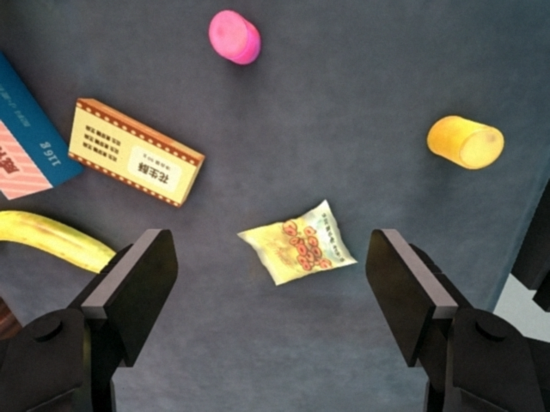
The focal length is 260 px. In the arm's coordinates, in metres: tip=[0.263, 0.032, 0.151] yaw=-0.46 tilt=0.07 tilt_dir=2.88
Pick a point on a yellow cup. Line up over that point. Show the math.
Yellow cup: at (451, 134)
Going straight down, the gripper lands at: (285, 139)
Gap right in the image: about 0.141 m
Gap up in the image: about 0.014 m
Image right, in the arm's axes = (cos(yaw), sin(yaw)) = (cos(-0.46), sin(-0.46)) = (0.896, -0.444)
Image up, in the arm's axes = (-sin(yaw), cos(yaw)) = (0.444, 0.896)
Move = gap right * image right + gap up * image up = 0.141 * (0.896, -0.444) + 0.014 * (0.444, 0.896) = (0.133, -0.050) m
Target = tip + move = (0.263, 0.032) + (0.133, -0.050) = (0.396, -0.018) m
Distance to move = sqrt(0.133^2 + (-0.050)^2) = 0.142 m
Lined up already (within 0.02 m)? 0.142 >= 0.02, so no
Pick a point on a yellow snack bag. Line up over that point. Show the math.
Yellow snack bag: at (312, 230)
Going straight down, the gripper lands at: (285, 139)
Gap right in the image: about 0.032 m
Gap up in the image: about -0.096 m
Image right, in the arm's axes = (cos(yaw), sin(yaw)) = (cos(-0.46), sin(-0.46)) = (0.896, -0.444)
Image up, in the arm's axes = (-sin(yaw), cos(yaw)) = (0.444, 0.896)
Move = gap right * image right + gap up * image up = 0.032 * (0.896, -0.444) + (-0.096) * (0.444, 0.896) = (-0.014, -0.100) m
Target = tip + move = (0.263, 0.032) + (-0.014, -0.100) = (0.249, -0.068) m
Distance to move = sqrt((-0.014)^2 + (-0.100)^2) = 0.101 m
Lined up already (within 0.02 m)? 0.101 >= 0.02, so no
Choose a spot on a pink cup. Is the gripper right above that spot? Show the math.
Pink cup: at (235, 45)
Going straight down, the gripper lands at: (285, 139)
Gap right in the image: about -0.036 m
Gap up in the image: about 0.078 m
Image right, in the arm's axes = (cos(yaw), sin(yaw)) = (cos(-0.46), sin(-0.46)) = (0.896, -0.444)
Image up, in the arm's axes = (-sin(yaw), cos(yaw)) = (0.444, 0.896)
Move = gap right * image right + gap up * image up = -0.036 * (0.896, -0.444) + 0.078 * (0.444, 0.896) = (0.002, 0.086) m
Target = tip + move = (0.263, 0.032) + (0.002, 0.086) = (0.265, 0.118) m
Distance to move = sqrt(0.002^2 + 0.086^2) = 0.086 m
Lined up (within 0.02 m)? 0.086 >= 0.02, so no
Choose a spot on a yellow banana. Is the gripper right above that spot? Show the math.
Yellow banana: at (49, 229)
Going straight down, the gripper lands at: (285, 139)
Gap right in the image: about -0.274 m
Gap up in the image: about -0.103 m
Image right, in the arm's axes = (cos(yaw), sin(yaw)) = (cos(-0.46), sin(-0.46)) = (0.896, -0.444)
Image up, in the arm's axes = (-sin(yaw), cos(yaw)) = (0.444, 0.896)
Move = gap right * image right + gap up * image up = -0.274 * (0.896, -0.444) + (-0.103) * (0.444, 0.896) = (-0.291, 0.029) m
Target = tip + move = (0.263, 0.032) + (-0.291, 0.029) = (-0.028, 0.061) m
Distance to move = sqrt((-0.291)^2 + 0.029^2) = 0.292 m
Lined up (within 0.02 m)? 0.292 >= 0.02, so no
